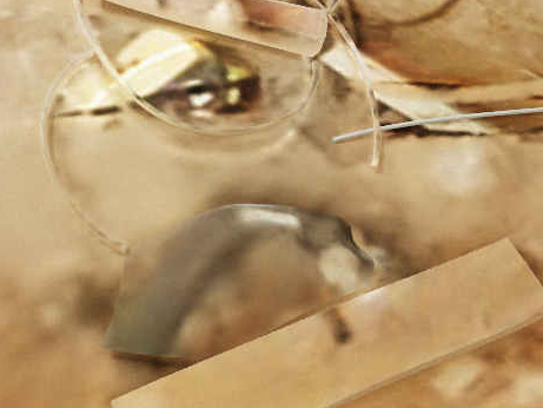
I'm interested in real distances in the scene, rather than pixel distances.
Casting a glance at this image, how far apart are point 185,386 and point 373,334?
0.176 meters

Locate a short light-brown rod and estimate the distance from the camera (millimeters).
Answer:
[225, 10], 921 millimeters

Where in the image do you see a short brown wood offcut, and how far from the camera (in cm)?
(284, 362), 71.7 cm

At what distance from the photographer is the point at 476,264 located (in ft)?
2.609

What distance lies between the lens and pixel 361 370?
720 millimetres

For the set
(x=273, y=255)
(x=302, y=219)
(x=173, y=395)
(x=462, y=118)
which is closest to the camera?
(x=173, y=395)

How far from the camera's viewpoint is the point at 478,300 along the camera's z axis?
77.4cm

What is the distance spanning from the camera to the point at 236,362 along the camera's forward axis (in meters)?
0.713

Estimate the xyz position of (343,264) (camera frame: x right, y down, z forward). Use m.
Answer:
(0.069, 0.059, 0.782)

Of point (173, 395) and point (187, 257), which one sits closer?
point (173, 395)

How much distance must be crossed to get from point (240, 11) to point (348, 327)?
38.9 cm

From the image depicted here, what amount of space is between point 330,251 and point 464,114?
0.266 m

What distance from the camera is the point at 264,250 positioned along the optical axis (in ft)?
2.443

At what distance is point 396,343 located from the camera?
29.06 inches

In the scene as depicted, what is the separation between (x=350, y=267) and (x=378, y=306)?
5.1 centimetres

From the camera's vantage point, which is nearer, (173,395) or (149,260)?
(173,395)

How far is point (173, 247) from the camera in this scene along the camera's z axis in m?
0.769

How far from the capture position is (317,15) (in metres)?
0.919

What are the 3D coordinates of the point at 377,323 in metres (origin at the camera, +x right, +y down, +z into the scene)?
(0.098, 0.111, 0.747)
